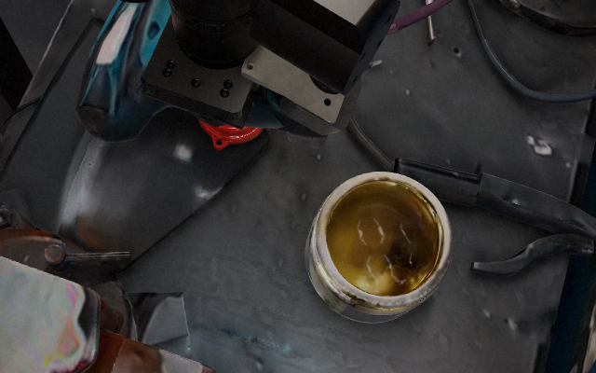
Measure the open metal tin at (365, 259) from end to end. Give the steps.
Physical size ~ 11.9 cm
Edges: (323, 302), (432, 193)
Size in pixels = sqrt((432 - 323)**2 + (302 - 193)**2) = 154 px
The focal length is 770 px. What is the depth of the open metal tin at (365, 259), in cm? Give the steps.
Depth = focal length * physical size / size in pixels = 770 * 11.9 / 154 = 59.5 cm
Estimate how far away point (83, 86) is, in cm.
57.6
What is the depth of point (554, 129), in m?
0.689
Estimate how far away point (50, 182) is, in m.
0.625
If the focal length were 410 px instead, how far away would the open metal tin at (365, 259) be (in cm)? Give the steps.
Depth = focal length * physical size / size in pixels = 410 * 11.9 / 154 = 31.7 cm
